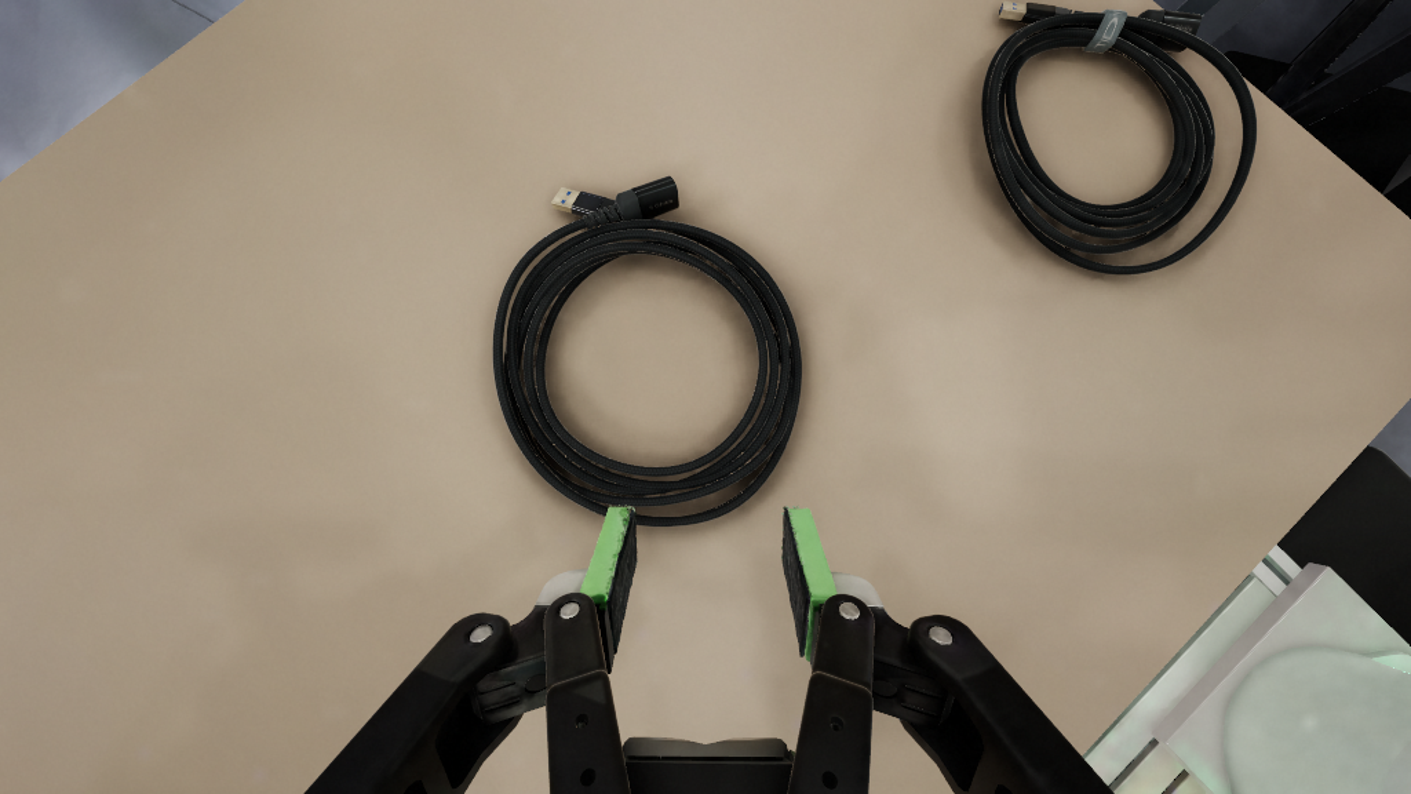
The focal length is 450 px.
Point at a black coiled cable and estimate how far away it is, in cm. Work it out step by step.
Pixel: (648, 203)
Edges: (534, 468), (745, 251)
Apparent span = √((745 − 534)² + (468 − 251)²) = 303 px
True span ≈ 15.1 cm
Depth = focal length × true span ÷ apparent span = 450 × 15.1 ÷ 303 = 22.4 cm
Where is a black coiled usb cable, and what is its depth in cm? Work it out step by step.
Pixel: (1196, 145)
Edges: (984, 134), (1255, 148)
Apparent span = √((1255 − 984)² + (148 − 134)²) = 271 px
True span ≈ 13.8 cm
Depth = focal length × true span ÷ apparent span = 450 × 13.8 ÷ 271 = 22.9 cm
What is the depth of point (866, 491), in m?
0.228
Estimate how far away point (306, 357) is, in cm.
23.8
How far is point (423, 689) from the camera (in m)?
0.088
